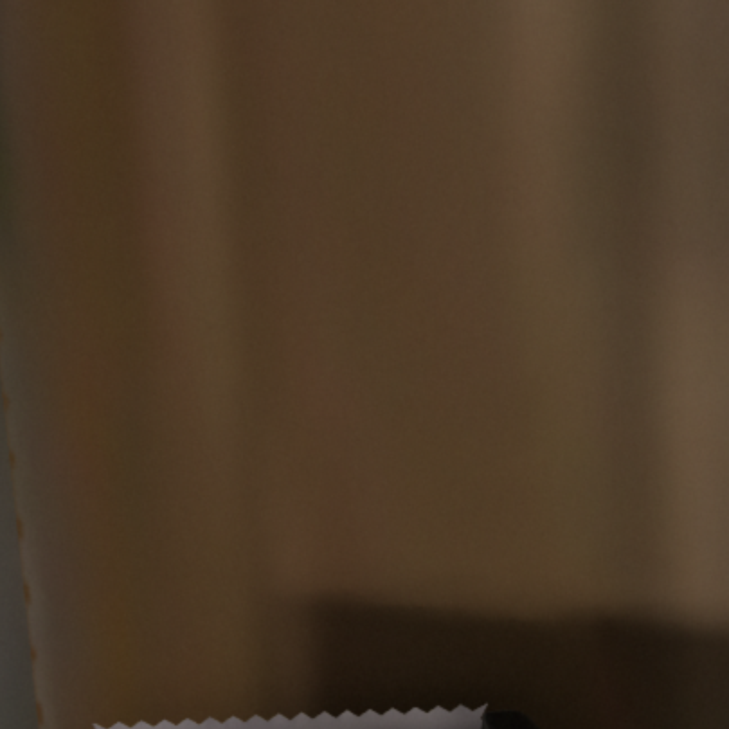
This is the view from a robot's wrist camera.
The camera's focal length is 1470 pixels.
how far away is the point at <441, 645> from the camera in this shot -> It's about 139 mm away.
Depth of the point at <357, 126> from the viewer? -> It's 134 mm away.
The point at <706, 726> is less than 200 mm from camera, true? Reply YES or NO. -> YES
Is the point at <614, 200> nearer to the camera than the point at <53, 308>, or the other way round? -> Should be the point at <614, 200>.
What's the camera depth reading for the point at <540, 375>? -> The depth is 130 mm.
